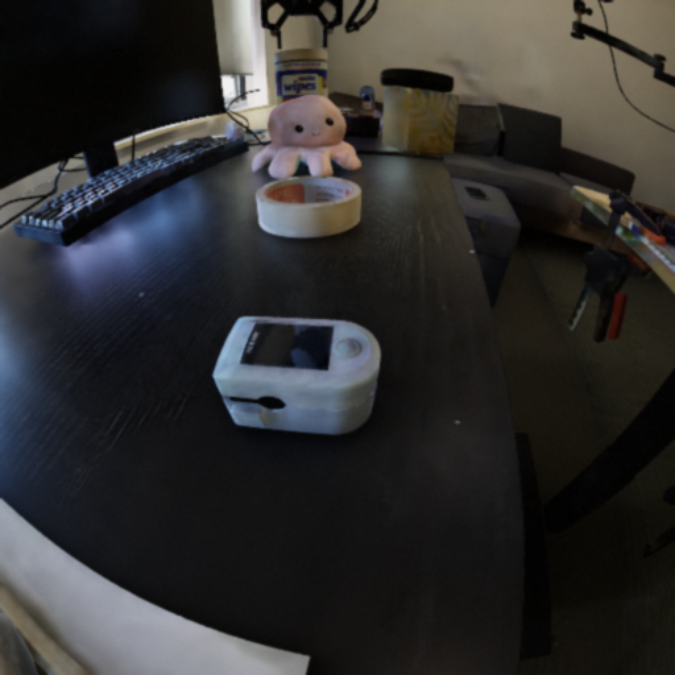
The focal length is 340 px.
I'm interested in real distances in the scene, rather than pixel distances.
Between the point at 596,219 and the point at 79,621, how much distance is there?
94.59 inches

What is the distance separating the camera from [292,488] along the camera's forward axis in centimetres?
11.8

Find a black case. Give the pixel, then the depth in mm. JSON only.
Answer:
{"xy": [411, 81], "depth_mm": 515}

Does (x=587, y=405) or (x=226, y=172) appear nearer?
(x=226, y=172)

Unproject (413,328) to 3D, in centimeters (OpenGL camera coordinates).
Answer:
(4.2, 0.5, -18.7)

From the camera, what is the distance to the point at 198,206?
355 mm

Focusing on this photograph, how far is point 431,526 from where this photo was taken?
10.5 centimetres

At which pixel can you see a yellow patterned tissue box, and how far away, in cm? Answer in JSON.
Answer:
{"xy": [411, 128], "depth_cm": 55.5}

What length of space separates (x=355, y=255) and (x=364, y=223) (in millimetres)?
65

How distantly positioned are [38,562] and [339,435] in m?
0.141

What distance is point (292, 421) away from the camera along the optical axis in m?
0.130

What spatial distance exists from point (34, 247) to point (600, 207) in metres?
0.826

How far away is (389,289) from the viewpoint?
21.7 centimetres

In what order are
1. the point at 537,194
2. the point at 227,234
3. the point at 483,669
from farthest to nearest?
1. the point at 537,194
2. the point at 227,234
3. the point at 483,669

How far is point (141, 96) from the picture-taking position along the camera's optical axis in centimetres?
39.3

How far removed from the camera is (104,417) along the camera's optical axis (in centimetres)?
13.7

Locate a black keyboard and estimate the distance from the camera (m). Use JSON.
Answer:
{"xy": [115, 191], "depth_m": 0.347}

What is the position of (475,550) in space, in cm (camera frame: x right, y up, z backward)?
(4.8, -7.4, -9.7)

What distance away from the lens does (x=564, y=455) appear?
0.861 m

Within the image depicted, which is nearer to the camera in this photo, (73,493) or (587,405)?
(73,493)
